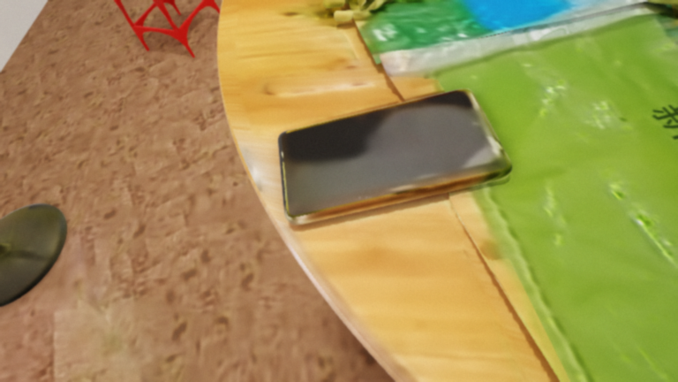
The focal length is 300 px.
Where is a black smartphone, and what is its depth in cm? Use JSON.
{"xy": [425, 149], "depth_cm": 21.3}
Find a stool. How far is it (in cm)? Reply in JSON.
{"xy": [175, 33], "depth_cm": 144.6}
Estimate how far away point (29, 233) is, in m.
1.130
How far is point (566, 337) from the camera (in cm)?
15.3
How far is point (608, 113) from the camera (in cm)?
21.5
